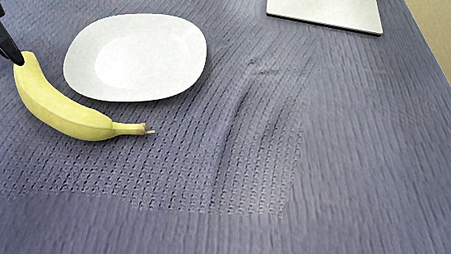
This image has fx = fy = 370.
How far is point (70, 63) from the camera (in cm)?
52.1
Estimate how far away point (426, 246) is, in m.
0.388
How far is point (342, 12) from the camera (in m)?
0.637
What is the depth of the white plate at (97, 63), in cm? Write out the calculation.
True size ~ 20.1 cm
Edges: (65, 57), (205, 57)
Size in pixels = 205 - 65 = 140 px
Distance = focal length * true size / size in pixels = 370 * 20.1 / 140 = 53.1 cm
